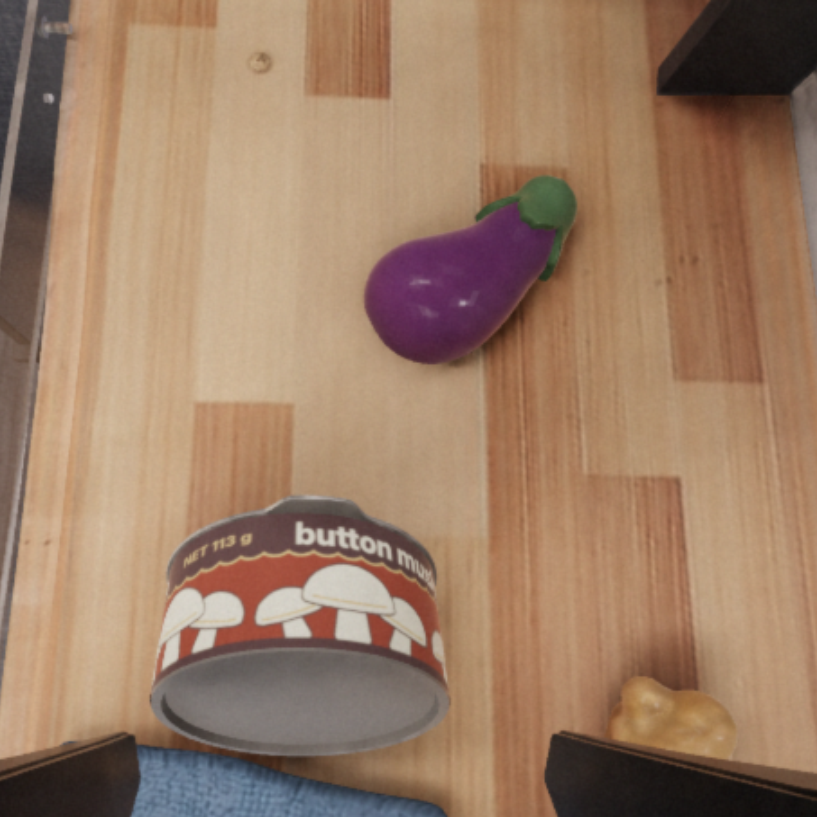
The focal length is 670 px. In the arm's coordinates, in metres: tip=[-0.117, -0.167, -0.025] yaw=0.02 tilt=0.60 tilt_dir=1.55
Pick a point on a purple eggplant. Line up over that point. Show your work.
Purple eggplant: at (417, 296)
Spot straight below the gripper: (331, 714)
Gap right in the picture ≈ 0.026 m
Gap up in the picture ≈ 0.111 m
Picture right, in the arm's axes = (cos(yaw), sin(yaw)) = (cos(0.02), sin(0.02)) = (1.000, 0.020)
Picture up, in the arm's axes = (-sin(yaw), cos(yaw)) = (-0.020, 1.000)
Move = gap right × picture right + gap up × picture up = 0.026 × (1.000, 0.020) + 0.111 × (-0.020, 1.000) = (0.024, 0.112) m
Target = tip + move = (-0.117, -0.167) + (0.024, 0.112) = (-0.093, -0.055) m
Distance to move = √(0.024² + 0.112²) = 0.115 m
Lined up to begin with (within 0.02 m)? 0.115 ≥ 0.02, so no
